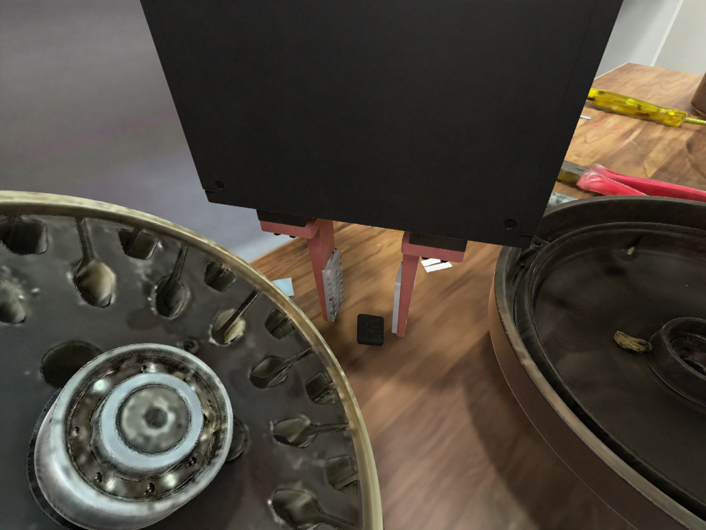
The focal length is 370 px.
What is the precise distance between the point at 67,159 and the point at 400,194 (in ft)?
1.806

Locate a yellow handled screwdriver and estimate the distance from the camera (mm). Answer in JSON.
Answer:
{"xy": [648, 109], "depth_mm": 451}

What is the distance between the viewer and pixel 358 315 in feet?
0.775

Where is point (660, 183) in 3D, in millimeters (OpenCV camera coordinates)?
(269, -71, 327)

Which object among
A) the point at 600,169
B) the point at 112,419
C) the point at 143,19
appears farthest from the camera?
the point at 143,19

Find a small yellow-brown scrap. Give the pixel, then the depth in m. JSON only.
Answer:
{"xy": [623, 339], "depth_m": 0.190}

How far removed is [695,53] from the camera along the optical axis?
1407 millimetres

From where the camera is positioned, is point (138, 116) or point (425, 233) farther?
point (138, 116)

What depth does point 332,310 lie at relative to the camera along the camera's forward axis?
0.216 meters

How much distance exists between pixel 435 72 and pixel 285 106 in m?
0.052

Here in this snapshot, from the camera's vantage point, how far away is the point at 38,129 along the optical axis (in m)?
0.465

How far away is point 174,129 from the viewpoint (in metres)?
0.571

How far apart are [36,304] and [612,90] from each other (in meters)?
0.694

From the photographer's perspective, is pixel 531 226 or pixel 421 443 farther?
pixel 421 443

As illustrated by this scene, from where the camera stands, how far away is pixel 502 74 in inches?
4.16

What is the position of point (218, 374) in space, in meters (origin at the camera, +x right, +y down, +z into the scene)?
(-0.041, 0.033, 0.113)

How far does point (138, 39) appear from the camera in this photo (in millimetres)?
487

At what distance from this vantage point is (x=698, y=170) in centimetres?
36.7

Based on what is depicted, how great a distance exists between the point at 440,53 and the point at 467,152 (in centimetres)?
3.1
